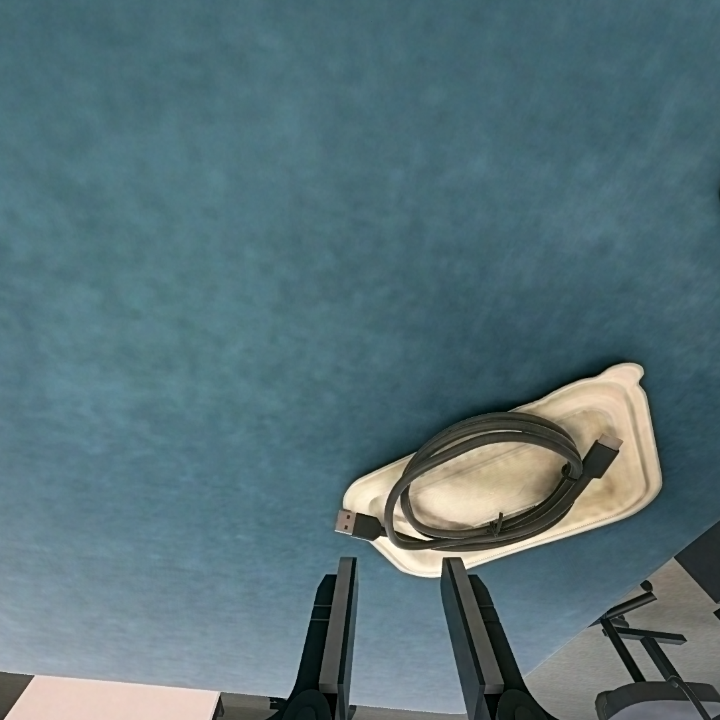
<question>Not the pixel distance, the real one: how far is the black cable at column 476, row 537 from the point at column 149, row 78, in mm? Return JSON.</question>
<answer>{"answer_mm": 274}</answer>
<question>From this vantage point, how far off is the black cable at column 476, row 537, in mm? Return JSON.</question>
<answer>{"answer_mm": 165}</answer>
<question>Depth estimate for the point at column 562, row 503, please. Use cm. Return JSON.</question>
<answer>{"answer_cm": 13.5}</answer>
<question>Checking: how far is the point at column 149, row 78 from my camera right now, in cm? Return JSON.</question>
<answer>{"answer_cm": 10.0}</answer>
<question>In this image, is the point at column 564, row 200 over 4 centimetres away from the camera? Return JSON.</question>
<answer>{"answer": true}</answer>
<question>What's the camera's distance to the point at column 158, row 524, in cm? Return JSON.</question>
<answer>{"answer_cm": 20.5}</answer>
